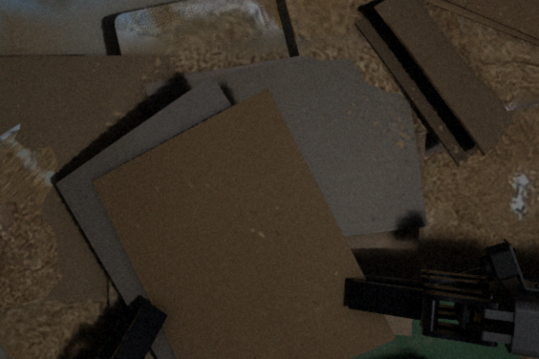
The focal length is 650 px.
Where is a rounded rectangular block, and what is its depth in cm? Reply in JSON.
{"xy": [199, 37], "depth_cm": 66.3}
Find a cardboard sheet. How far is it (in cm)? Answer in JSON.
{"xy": [89, 212], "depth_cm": 59.5}
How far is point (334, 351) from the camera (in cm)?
54.5
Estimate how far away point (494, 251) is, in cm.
50.8
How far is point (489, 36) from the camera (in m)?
0.671
